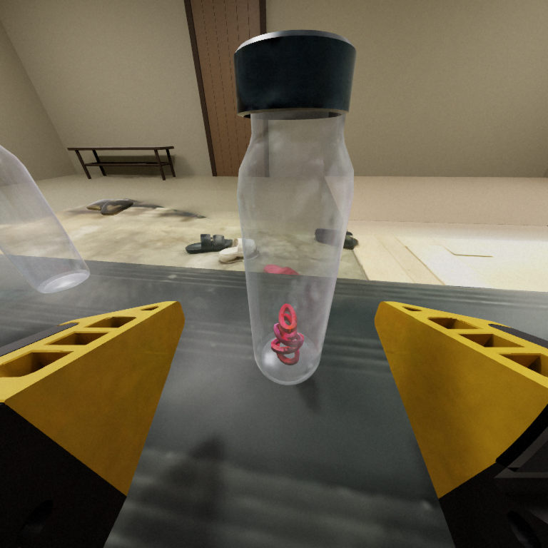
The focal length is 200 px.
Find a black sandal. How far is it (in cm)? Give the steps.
Pixel: (209, 245)
Edge pixels: (189, 245), (231, 240)
Size in pixels = √((231 − 189)² + (245 − 240)²) = 42 px
True size ≈ 24.9 cm
Depth = focal length × true size / size in pixels = 200 × 24.9 / 42 = 118.6 cm
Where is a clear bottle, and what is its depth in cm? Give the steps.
Pixel: (296, 297)
Edge pixels: (242, 247), (343, 247)
Size in pixels = 343 − 242 = 101 px
True size ≈ 4.0 cm
Depth = focal length × true size / size in pixels = 200 × 4.0 / 101 = 7.9 cm
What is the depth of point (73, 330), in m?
0.062
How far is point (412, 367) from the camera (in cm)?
7.4
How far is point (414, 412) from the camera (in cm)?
7.4
